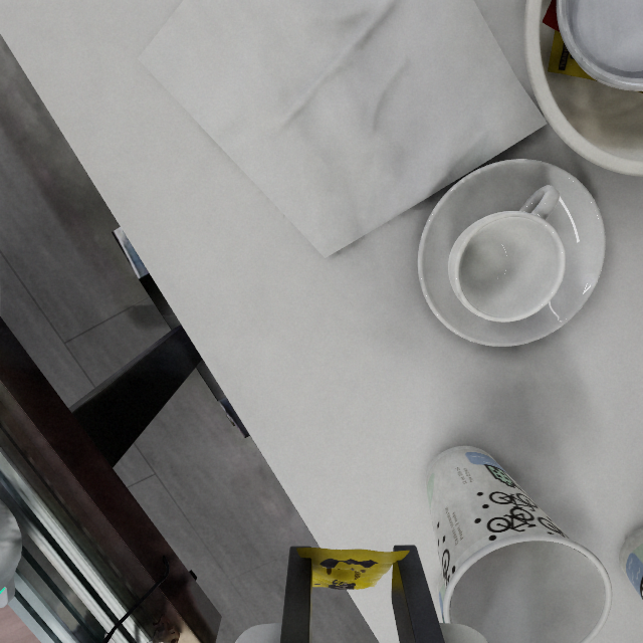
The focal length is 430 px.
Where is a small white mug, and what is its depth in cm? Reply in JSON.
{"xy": [527, 258], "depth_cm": 27.3}
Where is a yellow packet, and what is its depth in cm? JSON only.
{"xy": [366, 575], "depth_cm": 15.3}
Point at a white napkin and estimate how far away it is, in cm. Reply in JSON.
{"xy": [295, 113], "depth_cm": 27.3}
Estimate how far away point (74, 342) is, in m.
1.208
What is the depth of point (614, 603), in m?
0.370
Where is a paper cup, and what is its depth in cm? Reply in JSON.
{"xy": [509, 599], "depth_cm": 27.5}
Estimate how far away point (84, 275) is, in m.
1.162
